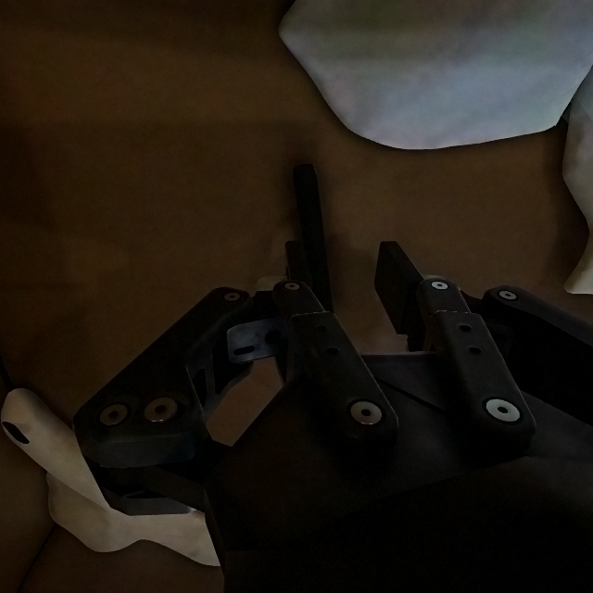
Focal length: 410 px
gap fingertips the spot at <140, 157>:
9.8cm
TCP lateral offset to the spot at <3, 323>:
19.9cm to the left
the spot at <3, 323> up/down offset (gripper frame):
7.4cm down
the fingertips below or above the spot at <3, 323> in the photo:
above
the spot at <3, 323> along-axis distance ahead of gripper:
6.8cm
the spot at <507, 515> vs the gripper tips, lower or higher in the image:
lower
